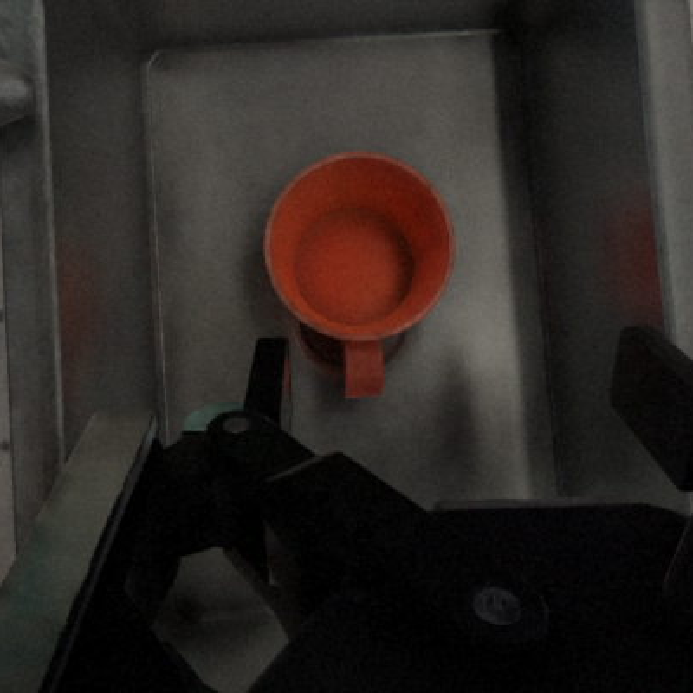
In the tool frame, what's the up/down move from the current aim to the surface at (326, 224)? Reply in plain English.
In the tool frame, the up-or-down offset from the tool line to the surface at (326, 224) is 0.3 in up.
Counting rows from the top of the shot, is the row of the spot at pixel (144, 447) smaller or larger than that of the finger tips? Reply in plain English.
The row number is larger for the spot at pixel (144, 447).
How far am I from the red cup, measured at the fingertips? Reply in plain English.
The gap from the gripper tips to the red cup is around 3.4 in.
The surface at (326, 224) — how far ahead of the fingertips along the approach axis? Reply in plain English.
Counting only the direction the gripper points, the surface at (326, 224) is ahead of the jaw tips by 3.2 in.
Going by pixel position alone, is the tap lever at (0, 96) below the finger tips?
No.
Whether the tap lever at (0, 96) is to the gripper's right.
No
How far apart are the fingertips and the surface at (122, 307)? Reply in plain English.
The gap from the gripper tips to the surface at (122, 307) is around 4.1 in.
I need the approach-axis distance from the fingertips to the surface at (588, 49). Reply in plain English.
Ignoring sideways offset, the surface at (588, 49) is ahead of the fingertips along the gripper's axis by 2.7 in.
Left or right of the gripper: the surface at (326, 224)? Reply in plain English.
From the hand's current position, the surface at (326, 224) is to the left.
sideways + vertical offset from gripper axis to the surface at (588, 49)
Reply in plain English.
Lining the jaws up with the surface at (588, 49) requires a translation of 2.0 in right and 2.6 in up.
